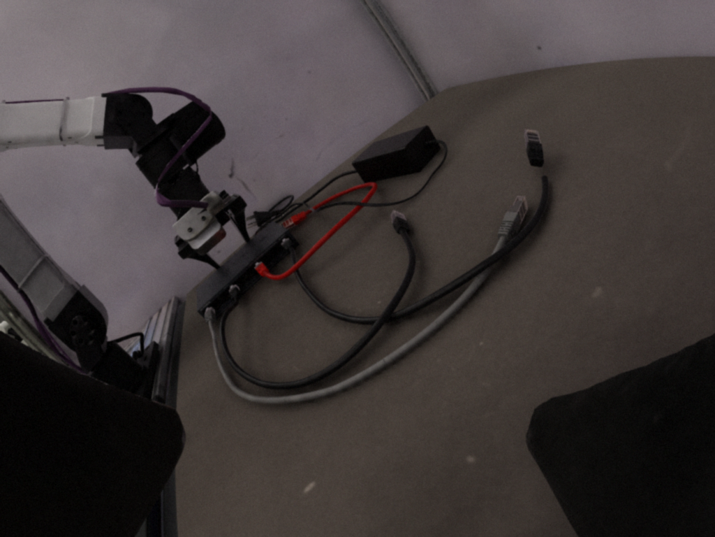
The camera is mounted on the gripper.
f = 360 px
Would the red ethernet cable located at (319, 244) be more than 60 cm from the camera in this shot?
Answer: nope
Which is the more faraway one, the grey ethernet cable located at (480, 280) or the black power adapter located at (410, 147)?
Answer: black power adapter
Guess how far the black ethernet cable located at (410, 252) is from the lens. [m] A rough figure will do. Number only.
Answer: 0.28
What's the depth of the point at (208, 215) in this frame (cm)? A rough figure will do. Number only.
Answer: 38
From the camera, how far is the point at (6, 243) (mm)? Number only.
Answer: 285
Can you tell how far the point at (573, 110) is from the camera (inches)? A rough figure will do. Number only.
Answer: 13
